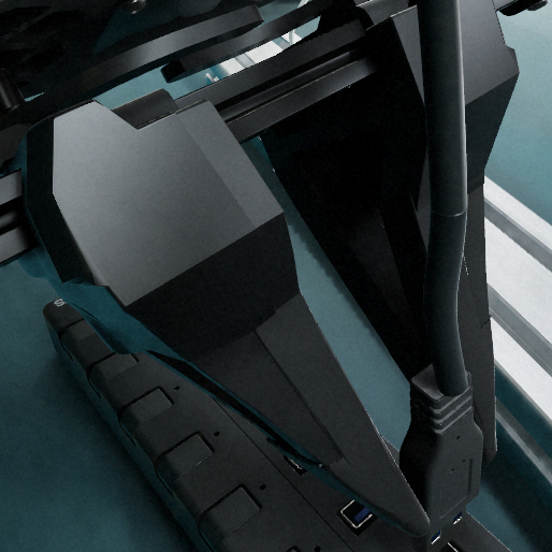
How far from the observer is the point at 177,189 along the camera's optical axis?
8.8 cm

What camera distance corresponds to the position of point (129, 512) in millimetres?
199

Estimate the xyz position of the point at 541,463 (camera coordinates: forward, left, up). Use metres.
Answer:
(0.179, -0.072, -0.049)

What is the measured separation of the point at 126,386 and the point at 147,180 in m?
0.128

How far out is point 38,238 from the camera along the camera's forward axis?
9.0 cm

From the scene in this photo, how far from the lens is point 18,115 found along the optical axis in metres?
0.105

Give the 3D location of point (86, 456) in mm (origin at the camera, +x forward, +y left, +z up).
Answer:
(214, 52, -50)

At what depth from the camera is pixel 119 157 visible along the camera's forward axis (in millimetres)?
85

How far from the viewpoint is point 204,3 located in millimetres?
131

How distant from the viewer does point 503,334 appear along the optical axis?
19.0 centimetres

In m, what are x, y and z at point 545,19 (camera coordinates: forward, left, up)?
(0.488, -0.217, 0.208)

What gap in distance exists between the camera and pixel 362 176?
6.01 inches

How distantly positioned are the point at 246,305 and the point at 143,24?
0.061m

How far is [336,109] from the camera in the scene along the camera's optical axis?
0.126 metres
